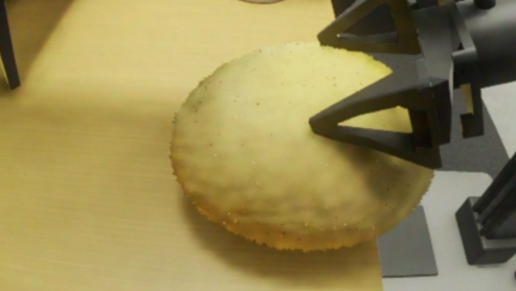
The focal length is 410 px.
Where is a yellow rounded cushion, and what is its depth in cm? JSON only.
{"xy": [286, 173], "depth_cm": 24.5}
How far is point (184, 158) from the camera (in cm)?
27.1
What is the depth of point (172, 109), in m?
0.41
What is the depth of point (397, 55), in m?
1.77
